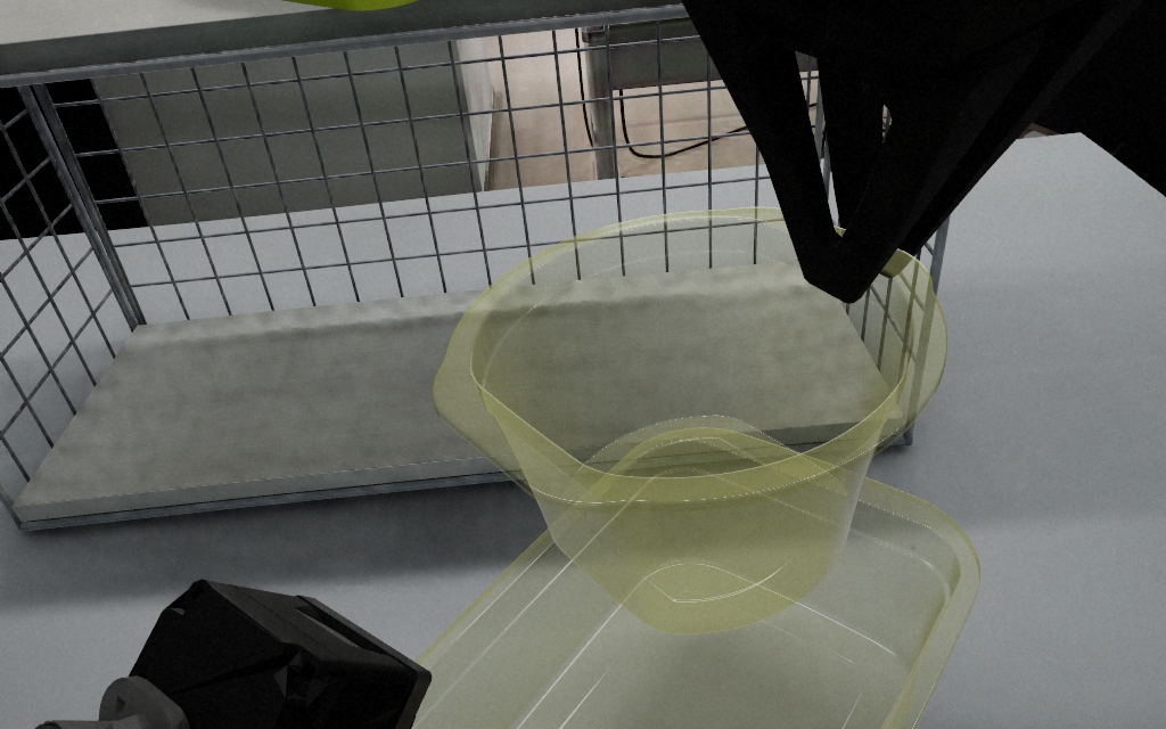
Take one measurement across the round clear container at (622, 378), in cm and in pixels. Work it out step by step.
Actual size: about 9.7 cm
Edges: (500, 276), (861, 488)
Apparent size = sqrt((861 - 500)^2 + (488 - 276)^2) = 419 px
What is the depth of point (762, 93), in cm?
18.6
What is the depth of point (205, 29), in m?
0.278
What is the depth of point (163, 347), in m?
0.480
